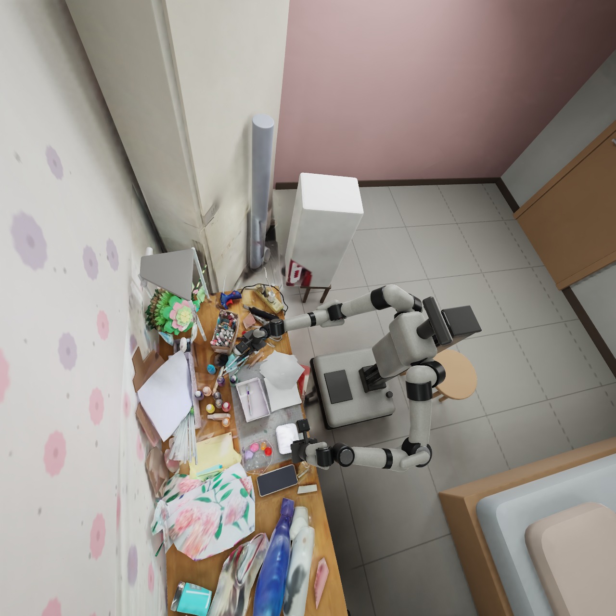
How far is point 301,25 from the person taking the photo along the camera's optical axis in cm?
184.2

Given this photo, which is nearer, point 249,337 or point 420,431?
point 420,431

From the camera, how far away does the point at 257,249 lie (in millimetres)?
2226

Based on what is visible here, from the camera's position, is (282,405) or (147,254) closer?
(147,254)

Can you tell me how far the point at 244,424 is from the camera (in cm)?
135.0

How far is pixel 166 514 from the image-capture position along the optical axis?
3.581 ft

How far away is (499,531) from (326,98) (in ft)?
9.551

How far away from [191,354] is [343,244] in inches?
39.96

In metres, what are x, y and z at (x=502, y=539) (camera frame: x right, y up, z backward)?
(0.994, -1.181, -1.571)

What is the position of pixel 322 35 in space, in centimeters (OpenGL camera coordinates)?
(8.8, 169.2, -191.3)

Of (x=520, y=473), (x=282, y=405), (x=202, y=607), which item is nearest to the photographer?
(x=202, y=607)

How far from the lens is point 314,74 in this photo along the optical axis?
2.106 metres

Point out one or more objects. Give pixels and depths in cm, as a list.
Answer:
- blue grey roll (261, 154): 152.6 cm
- gray cutting mat (264, 425): 136.2 cm
- crumpled bag (242, 578): 108.9 cm
- white bottle (296, 570): 108.7 cm

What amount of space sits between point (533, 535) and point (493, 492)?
0.315m

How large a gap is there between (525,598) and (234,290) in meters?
2.063

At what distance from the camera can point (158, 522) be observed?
103.7 cm

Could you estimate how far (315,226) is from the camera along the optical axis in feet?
5.364

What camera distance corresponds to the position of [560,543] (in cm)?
146.8
